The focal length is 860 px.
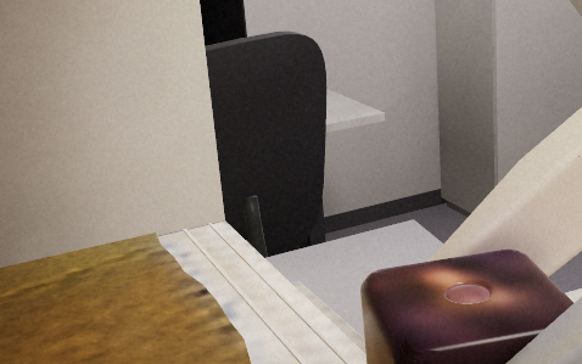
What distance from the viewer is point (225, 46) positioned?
1775mm

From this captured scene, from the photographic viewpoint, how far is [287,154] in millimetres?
1997

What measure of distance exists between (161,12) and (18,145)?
0.10 m

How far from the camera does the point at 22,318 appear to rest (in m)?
0.39

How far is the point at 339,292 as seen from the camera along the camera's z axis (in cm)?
135.4

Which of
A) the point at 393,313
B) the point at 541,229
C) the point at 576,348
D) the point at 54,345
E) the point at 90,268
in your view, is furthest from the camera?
the point at 90,268

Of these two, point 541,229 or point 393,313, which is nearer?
point 393,313

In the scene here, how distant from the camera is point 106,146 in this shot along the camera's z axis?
45.3 cm

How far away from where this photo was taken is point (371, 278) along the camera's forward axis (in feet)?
0.56

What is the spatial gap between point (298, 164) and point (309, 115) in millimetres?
123

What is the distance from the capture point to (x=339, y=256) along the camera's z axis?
1.48 metres

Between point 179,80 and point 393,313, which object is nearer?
point 393,313

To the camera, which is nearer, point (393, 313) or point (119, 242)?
point (393, 313)

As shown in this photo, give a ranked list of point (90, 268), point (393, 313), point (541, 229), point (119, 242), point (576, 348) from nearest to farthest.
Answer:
point (576, 348), point (393, 313), point (541, 229), point (90, 268), point (119, 242)

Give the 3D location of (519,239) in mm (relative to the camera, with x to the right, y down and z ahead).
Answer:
(48, 12, 179)

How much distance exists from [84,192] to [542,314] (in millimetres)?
341

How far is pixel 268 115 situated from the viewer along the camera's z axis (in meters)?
1.92

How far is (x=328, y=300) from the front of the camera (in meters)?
1.33

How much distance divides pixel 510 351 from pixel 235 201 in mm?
1809

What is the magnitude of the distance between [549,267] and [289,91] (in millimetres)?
1762

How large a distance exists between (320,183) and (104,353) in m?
1.76

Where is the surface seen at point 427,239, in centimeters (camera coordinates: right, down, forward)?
(24.1, 10.1, 151.6)

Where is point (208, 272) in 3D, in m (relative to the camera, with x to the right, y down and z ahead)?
(-0.040, 0.044, 0.427)
